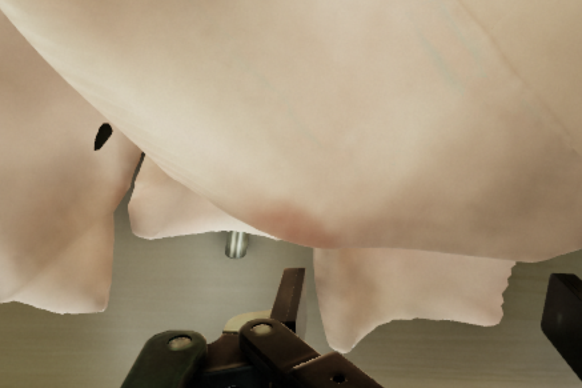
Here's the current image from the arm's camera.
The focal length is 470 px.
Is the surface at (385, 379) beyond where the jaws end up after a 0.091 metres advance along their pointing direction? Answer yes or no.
no

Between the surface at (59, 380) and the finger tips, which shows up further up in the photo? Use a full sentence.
In the photo, the finger tips appear further up.

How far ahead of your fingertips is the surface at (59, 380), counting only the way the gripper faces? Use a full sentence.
The approach-axis offset between the TCP and the surface at (59, 380) is 0.047 metres.

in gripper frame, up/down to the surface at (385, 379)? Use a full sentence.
Viewed through the wrist-mounted camera, the surface at (385, 379) is displaced vertically from the gripper's boresight by 0.072 metres down.

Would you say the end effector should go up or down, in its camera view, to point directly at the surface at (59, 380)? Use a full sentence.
In the wrist camera frame, the gripper points at the surface at (59, 380) by going down.

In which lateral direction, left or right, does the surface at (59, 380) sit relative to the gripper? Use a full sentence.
With respect to the fingers, the surface at (59, 380) is located on the left.

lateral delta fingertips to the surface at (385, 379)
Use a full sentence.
The left/right displacement of the surface at (385, 379) relative to the tool tip is 0.005 metres to the left.

